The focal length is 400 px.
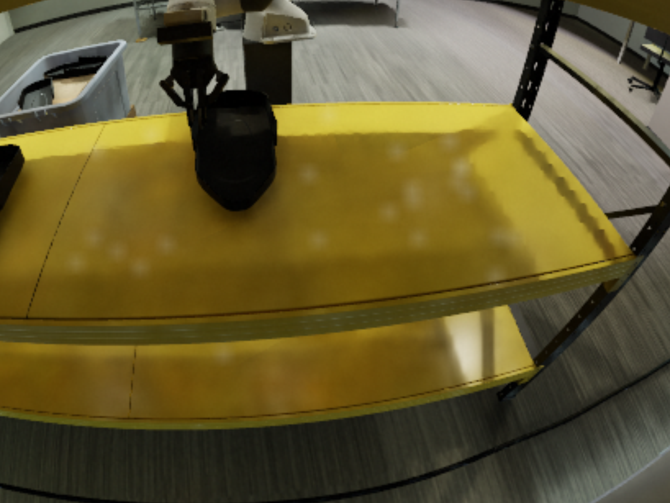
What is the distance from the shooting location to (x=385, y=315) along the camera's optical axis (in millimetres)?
489

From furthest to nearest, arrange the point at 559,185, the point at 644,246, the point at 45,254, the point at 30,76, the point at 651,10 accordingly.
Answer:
the point at 30,76 → the point at 559,185 → the point at 644,246 → the point at 45,254 → the point at 651,10

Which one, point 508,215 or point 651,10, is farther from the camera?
point 508,215

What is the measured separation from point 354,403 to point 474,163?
1.740ft

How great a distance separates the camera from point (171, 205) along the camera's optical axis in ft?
1.825

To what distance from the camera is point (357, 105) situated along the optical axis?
785 mm

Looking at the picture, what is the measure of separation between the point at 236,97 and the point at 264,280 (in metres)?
0.429

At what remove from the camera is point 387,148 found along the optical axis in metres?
0.689

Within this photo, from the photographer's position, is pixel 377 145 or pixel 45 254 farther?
pixel 377 145

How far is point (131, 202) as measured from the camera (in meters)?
0.554

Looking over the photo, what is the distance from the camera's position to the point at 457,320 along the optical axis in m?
0.946

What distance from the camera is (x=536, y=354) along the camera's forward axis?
35.35 inches

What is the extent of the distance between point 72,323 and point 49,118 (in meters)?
0.983

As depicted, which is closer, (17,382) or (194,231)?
(194,231)

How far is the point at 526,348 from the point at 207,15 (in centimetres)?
99.3

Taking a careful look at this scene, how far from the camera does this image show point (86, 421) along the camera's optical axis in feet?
2.285

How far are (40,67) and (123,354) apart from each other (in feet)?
4.392

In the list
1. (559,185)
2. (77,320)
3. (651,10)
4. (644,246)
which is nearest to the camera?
(651,10)

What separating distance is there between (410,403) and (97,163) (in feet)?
2.612

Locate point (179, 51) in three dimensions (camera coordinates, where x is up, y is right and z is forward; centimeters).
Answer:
(33.3, -25.8, 57.2)

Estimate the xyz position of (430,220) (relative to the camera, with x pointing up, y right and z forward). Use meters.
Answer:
(0.044, 0.140, 0.575)

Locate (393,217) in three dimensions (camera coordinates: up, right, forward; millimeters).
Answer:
(49, 86, 574)

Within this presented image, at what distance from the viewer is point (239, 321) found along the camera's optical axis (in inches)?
17.50
